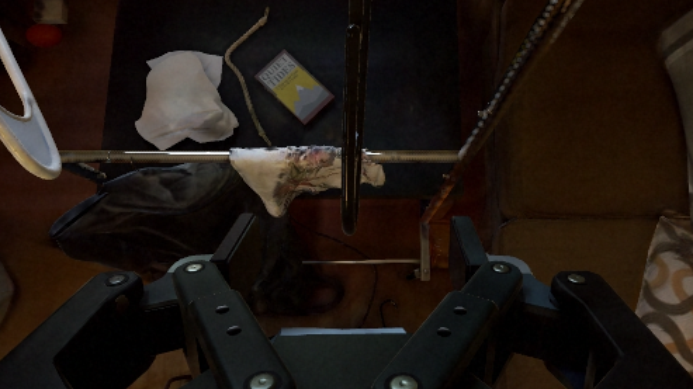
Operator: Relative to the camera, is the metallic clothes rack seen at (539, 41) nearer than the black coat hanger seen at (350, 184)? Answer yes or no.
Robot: No
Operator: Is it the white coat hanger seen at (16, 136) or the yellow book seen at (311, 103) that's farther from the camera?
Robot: yellow book
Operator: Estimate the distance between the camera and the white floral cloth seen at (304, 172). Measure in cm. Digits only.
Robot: 91
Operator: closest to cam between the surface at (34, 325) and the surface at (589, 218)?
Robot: surface at (589, 218)
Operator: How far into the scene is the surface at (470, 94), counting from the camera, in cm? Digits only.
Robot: 179
